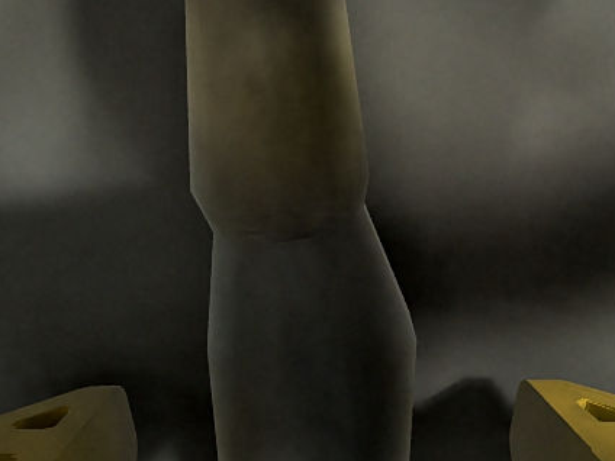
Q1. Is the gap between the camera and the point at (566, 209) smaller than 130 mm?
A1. Yes

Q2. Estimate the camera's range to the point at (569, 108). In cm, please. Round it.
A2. 8 cm

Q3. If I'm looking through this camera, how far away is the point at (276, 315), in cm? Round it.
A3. 7 cm

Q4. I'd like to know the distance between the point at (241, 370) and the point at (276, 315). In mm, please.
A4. 8 mm

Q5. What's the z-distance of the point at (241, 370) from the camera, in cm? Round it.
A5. 7 cm

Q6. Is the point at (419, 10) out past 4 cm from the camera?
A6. Yes

